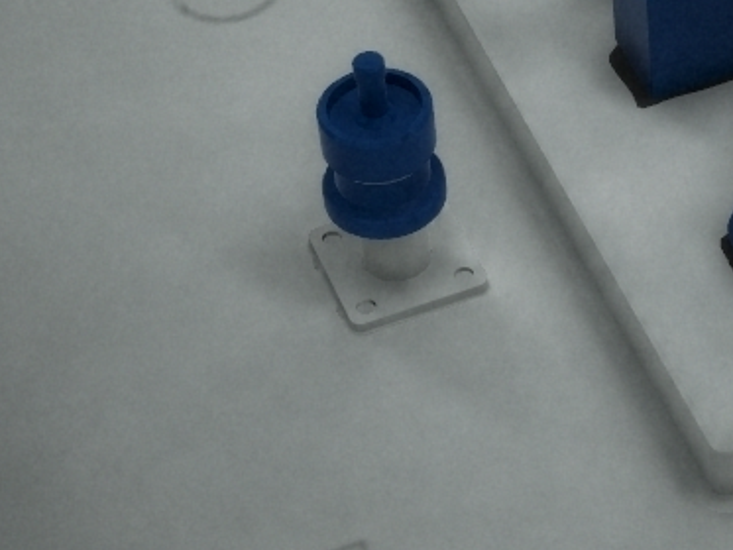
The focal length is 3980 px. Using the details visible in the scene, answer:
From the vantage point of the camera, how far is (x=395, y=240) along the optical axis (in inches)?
18.47

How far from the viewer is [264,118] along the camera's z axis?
49.8 centimetres

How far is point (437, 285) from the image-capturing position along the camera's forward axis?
473 mm

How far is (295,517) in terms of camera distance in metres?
0.45

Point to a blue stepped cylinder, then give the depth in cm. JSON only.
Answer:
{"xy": [395, 122], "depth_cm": 45.9}

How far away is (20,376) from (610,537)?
0.246ft

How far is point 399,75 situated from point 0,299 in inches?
2.28

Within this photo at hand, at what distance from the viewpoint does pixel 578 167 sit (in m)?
0.47

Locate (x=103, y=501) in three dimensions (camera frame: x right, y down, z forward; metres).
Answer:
(-0.030, 0.026, 0.457)

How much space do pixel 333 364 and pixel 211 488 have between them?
0.90 inches

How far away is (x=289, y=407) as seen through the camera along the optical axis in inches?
18.27

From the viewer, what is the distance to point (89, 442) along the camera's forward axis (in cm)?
46.3

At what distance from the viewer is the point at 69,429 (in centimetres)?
46.5

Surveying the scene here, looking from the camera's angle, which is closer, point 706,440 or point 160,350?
point 706,440

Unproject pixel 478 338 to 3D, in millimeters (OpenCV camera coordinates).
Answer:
(13, 8, 469)

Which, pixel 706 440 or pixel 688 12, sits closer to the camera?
pixel 706 440
